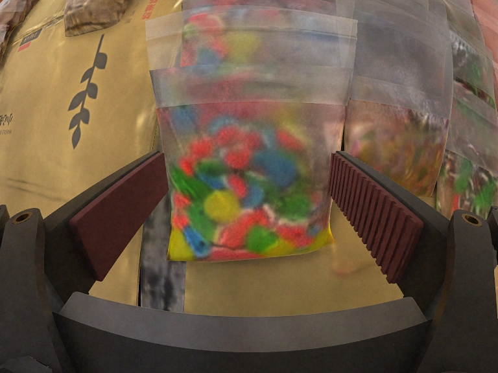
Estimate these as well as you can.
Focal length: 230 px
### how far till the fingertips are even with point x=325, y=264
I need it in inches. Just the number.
1.0

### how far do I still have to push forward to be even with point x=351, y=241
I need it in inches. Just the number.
1.3

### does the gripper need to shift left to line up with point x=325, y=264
no

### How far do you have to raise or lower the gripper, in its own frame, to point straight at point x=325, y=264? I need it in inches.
down: 3.9

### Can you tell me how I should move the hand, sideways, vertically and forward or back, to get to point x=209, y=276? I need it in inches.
left: 1.3, then down: 4.3, then forward: 0.8

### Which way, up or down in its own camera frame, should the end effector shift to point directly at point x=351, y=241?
down

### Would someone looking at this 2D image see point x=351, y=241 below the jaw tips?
yes

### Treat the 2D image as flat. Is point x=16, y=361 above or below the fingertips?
below

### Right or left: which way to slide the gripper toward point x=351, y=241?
right

